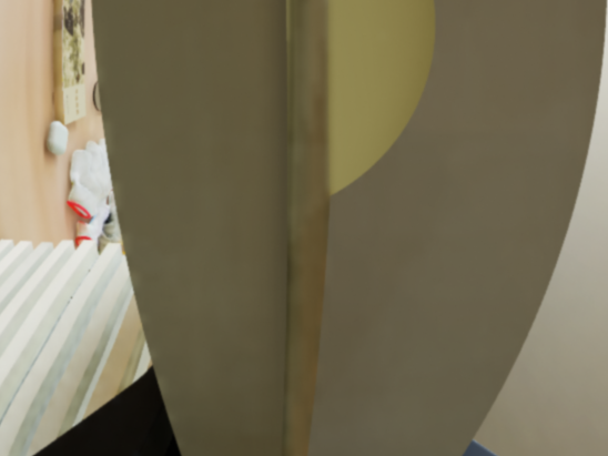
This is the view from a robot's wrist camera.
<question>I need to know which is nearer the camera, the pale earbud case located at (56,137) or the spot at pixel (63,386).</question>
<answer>the spot at pixel (63,386)</answer>
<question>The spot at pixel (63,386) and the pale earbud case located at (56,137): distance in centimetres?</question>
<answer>44.9 centimeters</answer>
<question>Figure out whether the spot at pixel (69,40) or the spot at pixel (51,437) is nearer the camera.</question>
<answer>the spot at pixel (51,437)</answer>
